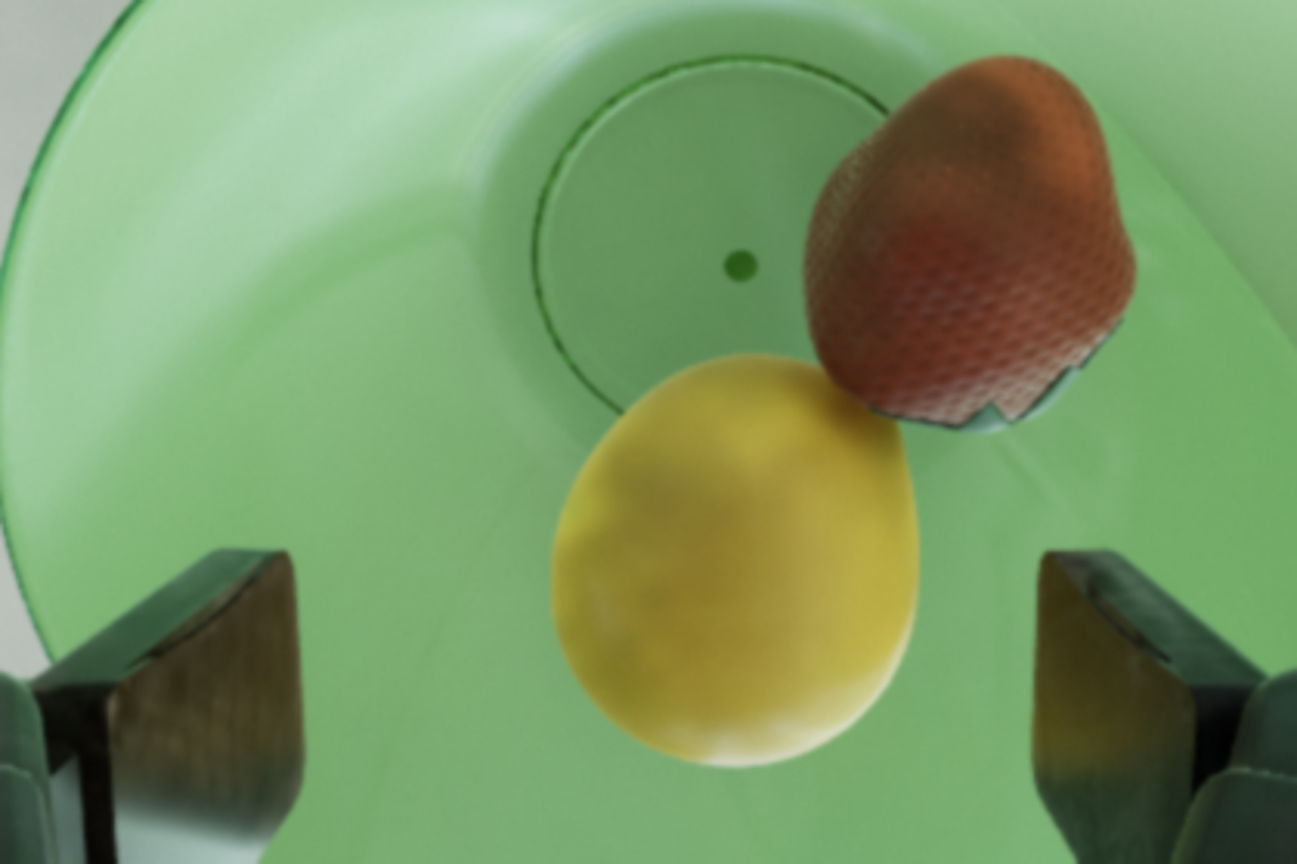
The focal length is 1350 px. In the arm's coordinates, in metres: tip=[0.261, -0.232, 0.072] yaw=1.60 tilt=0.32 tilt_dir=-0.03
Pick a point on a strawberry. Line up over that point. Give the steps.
Strawberry: pixel (973, 215)
Where the gripper would land: (692, 264)
Error right in the image: about 0.035 m
Error up in the image: about 0.022 m
Image right, in the arm's axes = (cos(yaw), sin(yaw)) = (cos(1.60), sin(1.60)) = (-0.029, 1.000)
Image up, in the arm's axes = (-sin(yaw), cos(yaw)) = (-1.000, -0.029)
Move = error right * image right + error up * image up = 0.035 * (-0.029, 1.000) + 0.022 * (-1.000, -0.029) = (-0.023, 0.034) m
Goal = tip + move = (0.261, -0.232) + (-0.023, 0.034) = (0.238, -0.198) m
Length of the move = sqrt((-0.023)^2 + 0.034^2) = 0.041 m
Already lined up (within 0.02 m)? 0.041 >= 0.02, so no
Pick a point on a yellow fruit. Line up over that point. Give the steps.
Yellow fruit: pixel (688, 531)
Where the gripper would land: (692, 264)
Error right in the image: about 0.000 m
Error up in the image: about -0.019 m
Image right, in the arm's axes = (cos(yaw), sin(yaw)) = (cos(1.60), sin(1.60)) = (-0.029, 1.000)
Image up, in the arm's axes = (-sin(yaw), cos(yaw)) = (-1.000, -0.029)
Move = error right * image right + error up * image up = 0.000 * (-0.029, 1.000) + (-0.019) * (-1.000, -0.029) = (0.019, 0.001) m
Goal = tip + move = (0.261, -0.232) + (0.019, 0.001) = (0.280, -0.231) m
Length of the move = sqrt(0.019^2 + 0.001^2) = 0.019 m
Already lined up (within 0.02 m)? 0.019 < 0.02, so yes
